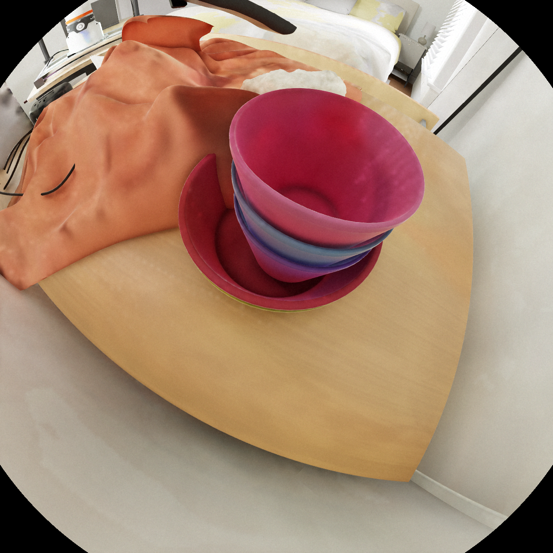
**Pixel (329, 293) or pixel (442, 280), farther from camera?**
pixel (442, 280)

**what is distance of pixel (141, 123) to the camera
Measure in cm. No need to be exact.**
about 12 centimetres

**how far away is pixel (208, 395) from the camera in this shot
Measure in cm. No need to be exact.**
about 14 centimetres

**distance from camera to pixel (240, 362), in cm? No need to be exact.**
about 15 centimetres

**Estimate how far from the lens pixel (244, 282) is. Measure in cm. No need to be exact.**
about 15 centimetres

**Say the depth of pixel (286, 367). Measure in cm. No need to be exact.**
about 15 centimetres

